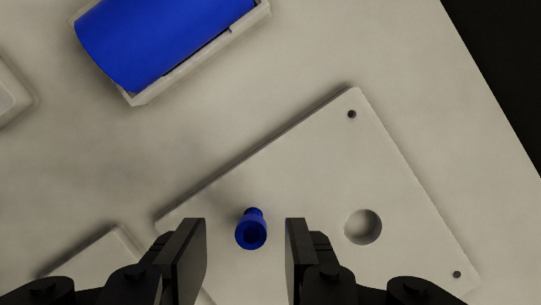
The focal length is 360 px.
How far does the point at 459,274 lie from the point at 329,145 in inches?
3.46

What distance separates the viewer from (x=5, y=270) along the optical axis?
173 millimetres

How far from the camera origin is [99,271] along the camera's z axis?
165mm

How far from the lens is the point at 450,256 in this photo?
0.16m

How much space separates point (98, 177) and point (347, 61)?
0.12 m

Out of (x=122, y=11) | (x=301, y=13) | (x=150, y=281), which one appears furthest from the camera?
(x=301, y=13)

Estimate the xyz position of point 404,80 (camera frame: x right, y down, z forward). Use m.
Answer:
(0.059, -0.032, 0.156)

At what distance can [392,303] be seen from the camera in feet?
0.25

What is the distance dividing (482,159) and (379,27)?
0.08m

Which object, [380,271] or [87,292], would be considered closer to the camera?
[87,292]

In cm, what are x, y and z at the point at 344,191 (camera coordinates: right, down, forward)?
(3.3, 1.7, 15.8)

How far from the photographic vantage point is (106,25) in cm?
12.1

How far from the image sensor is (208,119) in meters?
0.16

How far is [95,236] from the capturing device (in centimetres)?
17.0

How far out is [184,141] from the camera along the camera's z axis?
0.16 m

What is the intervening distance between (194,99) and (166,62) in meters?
0.03

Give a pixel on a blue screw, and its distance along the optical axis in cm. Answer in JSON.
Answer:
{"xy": [247, 231], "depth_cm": 14.5}

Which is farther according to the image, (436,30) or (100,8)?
(436,30)
